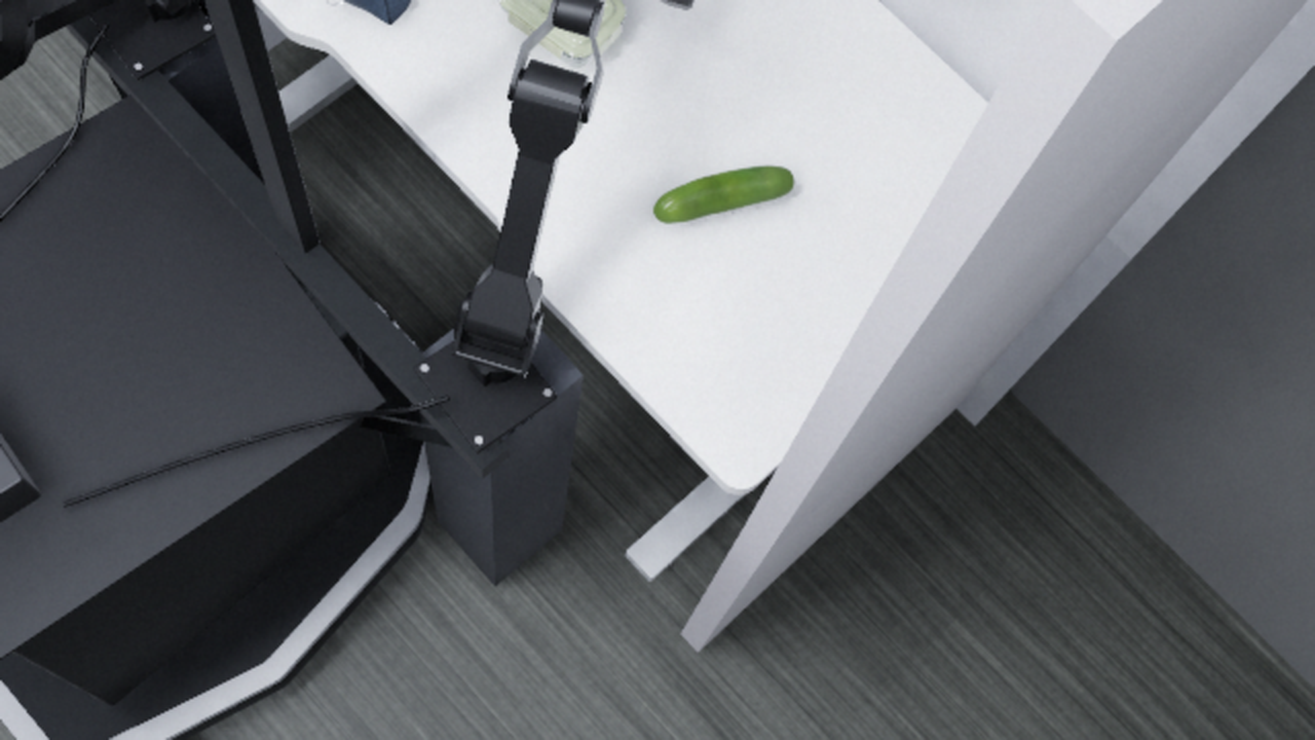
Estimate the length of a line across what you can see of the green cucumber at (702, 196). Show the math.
Real span ≈ 17.3 cm
Endpoints: (653, 209), (792, 174)
Apparent span = √((792 − 653)² + (209 − 174)²) = 143 px
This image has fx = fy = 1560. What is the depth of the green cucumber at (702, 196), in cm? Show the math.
Depth = focal length × real span / apparent span = 1560 × 17.3 / 143 = 188.7 cm
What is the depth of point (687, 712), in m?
2.412
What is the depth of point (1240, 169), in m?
1.837
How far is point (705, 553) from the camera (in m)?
2.499
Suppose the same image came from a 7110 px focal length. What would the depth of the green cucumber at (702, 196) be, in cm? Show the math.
Depth = focal length × real span / apparent span = 7110 × 17.3 / 143 = 860.2 cm
